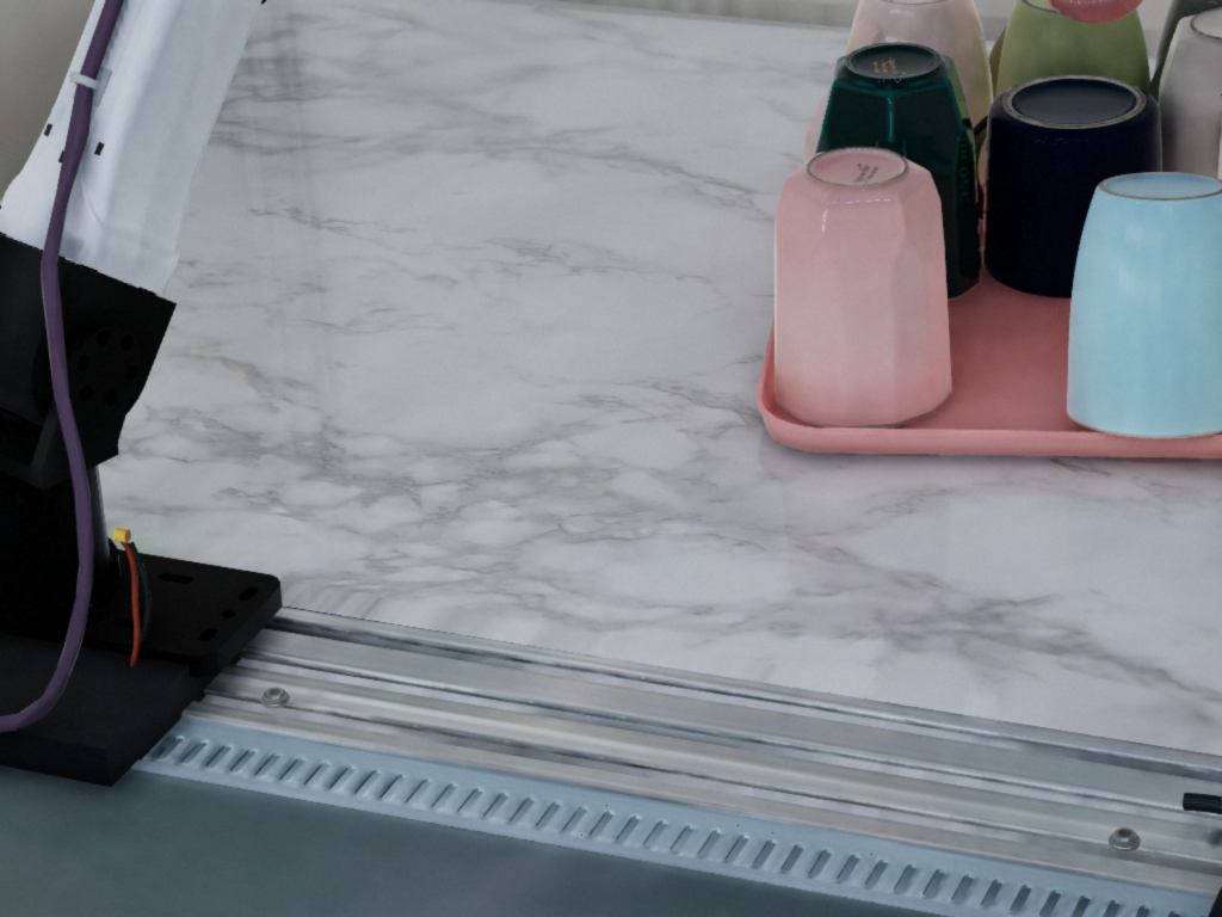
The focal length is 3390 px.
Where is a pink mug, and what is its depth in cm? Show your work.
Position in the image: (827, 346)
Opposite edges: (774, 287), (946, 287)
Size in the image = 946 - 774 = 172 px
True size ≈ 7.8 cm
Depth = focal length * true size / size in the image = 3390 * 7.8 / 172 = 153.7 cm
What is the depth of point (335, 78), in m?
1.987
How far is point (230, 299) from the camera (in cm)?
172.2
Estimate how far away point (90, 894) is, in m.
1.261
